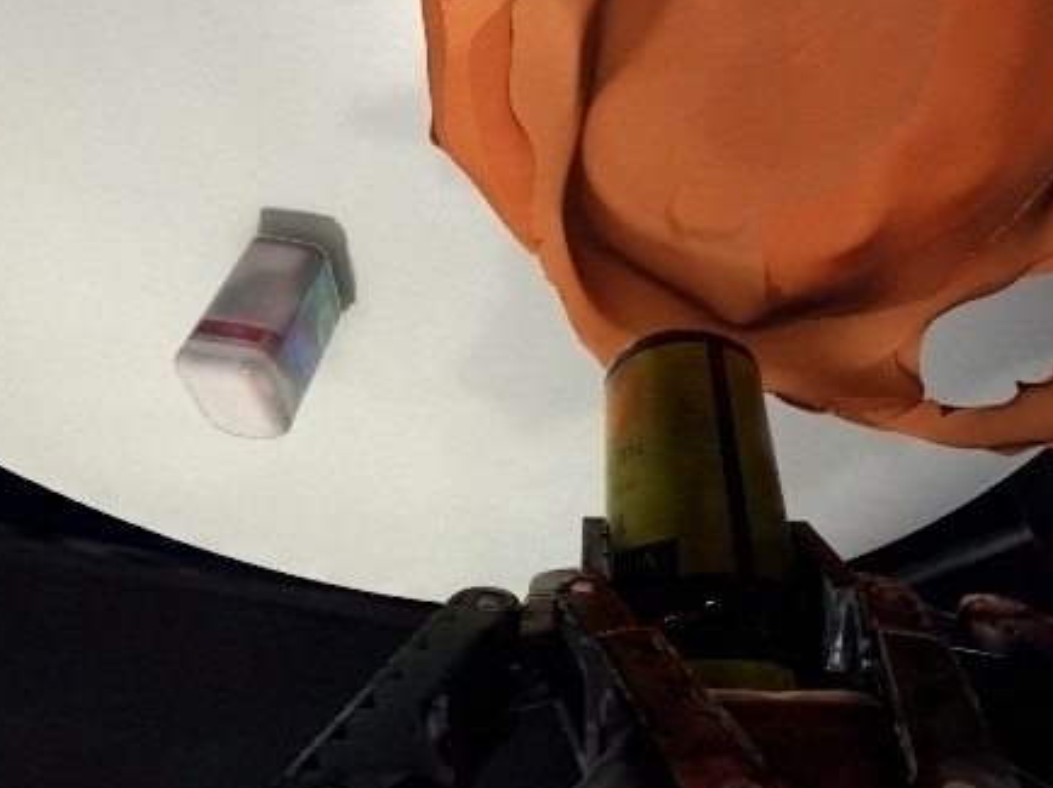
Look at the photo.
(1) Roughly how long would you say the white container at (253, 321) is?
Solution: approximately 10.4 cm
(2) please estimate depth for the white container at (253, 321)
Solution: approximately 27.7 cm
